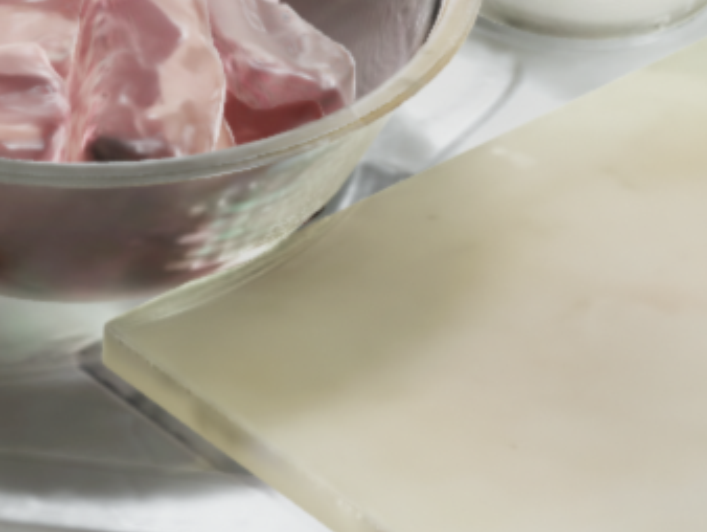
- If you measured straight from the spot at pixel (505, 516) to the spot at pixel (680, 445) with a ruler, what would you get?
[A] 0.14 m
[B] 0.04 m
[C] 0.07 m
- [C] 0.07 m
- Work out how far the spot at pixel (553, 271) is from the camera's viewpoint.
[A] 8.74 m
[B] 0.99 m
[C] 2.04 m
[D] 4.22 m
- [C] 2.04 m
- How far into the scene is the spot at pixel (680, 445), counting from the camera?
[A] 20.34 m
[B] 1.97 m
[C] 4.28 m
[D] 9.34 m
- [B] 1.97 m
